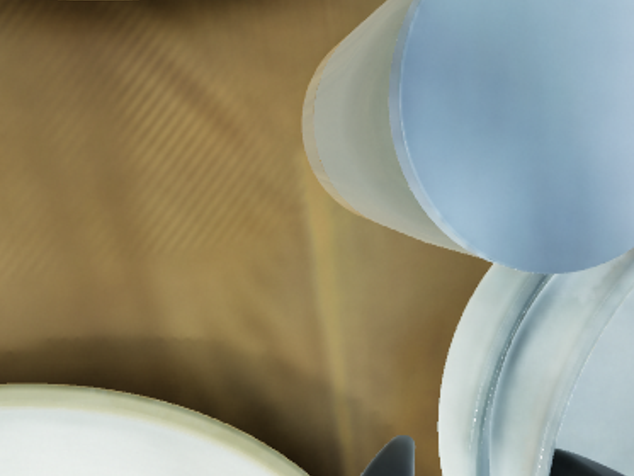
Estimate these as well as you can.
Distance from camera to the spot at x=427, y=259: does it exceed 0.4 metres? no
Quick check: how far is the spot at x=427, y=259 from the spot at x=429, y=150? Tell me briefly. I get 0.109 metres.
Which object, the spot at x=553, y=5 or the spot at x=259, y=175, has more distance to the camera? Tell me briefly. Farther: the spot at x=259, y=175
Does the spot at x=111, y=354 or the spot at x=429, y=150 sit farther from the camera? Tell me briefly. It's the spot at x=111, y=354.
